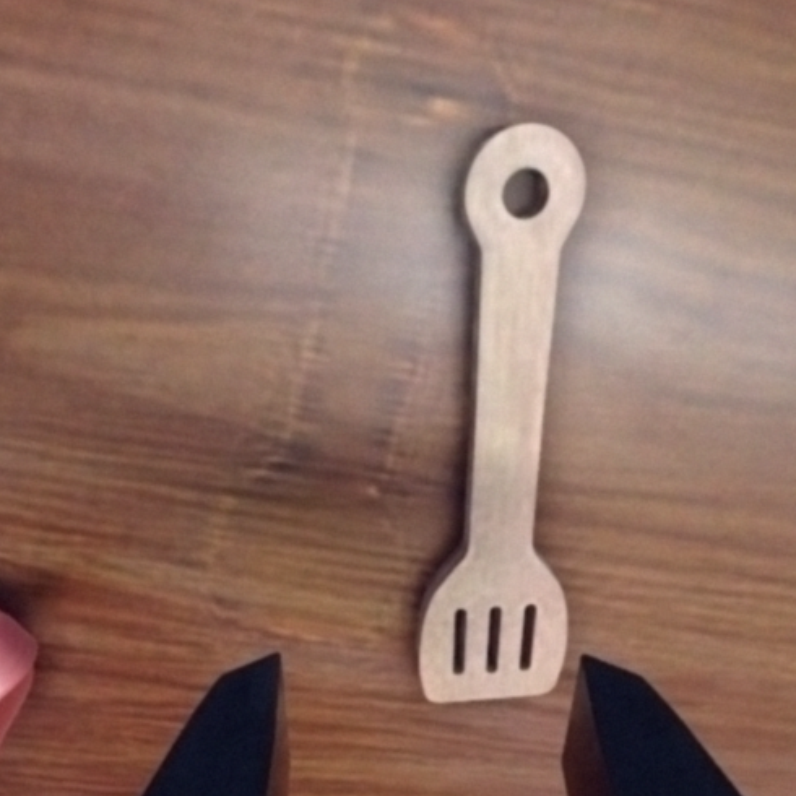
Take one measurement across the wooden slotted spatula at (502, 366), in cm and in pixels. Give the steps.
True size ≈ 15.0 cm
Edges: (488, 698), (513, 125)
Apparent size = √((513 - 488)² + (698 - 125)²) = 574 px
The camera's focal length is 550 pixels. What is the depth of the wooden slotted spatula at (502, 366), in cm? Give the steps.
Distance from the camera = focal length · true size / apparent size = 550 · 15.0 / 574 = 14.4 cm
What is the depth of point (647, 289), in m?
0.128
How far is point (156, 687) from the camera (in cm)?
17.7
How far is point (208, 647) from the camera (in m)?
0.171
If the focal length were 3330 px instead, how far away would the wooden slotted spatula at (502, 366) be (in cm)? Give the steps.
Distance from the camera = focal length · true size / apparent size = 3330 · 15.0 / 574 = 87.0 cm
